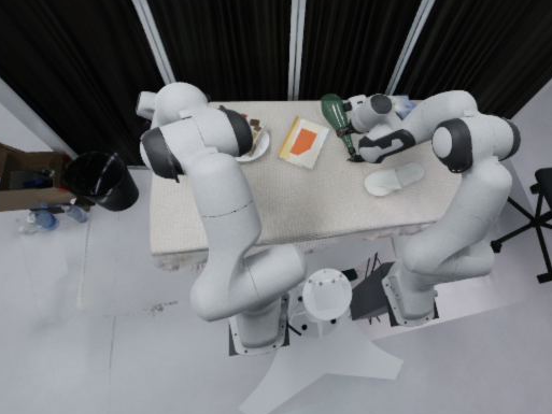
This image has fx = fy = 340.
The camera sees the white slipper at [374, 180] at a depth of 130.9 cm.
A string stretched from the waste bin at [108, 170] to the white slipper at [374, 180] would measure 139.7 cm.
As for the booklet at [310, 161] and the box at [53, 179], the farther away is the box.
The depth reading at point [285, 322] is 111.5 cm.
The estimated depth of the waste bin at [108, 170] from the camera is 201.6 cm.
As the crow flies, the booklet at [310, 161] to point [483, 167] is 76.2 cm.
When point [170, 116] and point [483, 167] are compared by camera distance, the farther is point [170, 116].
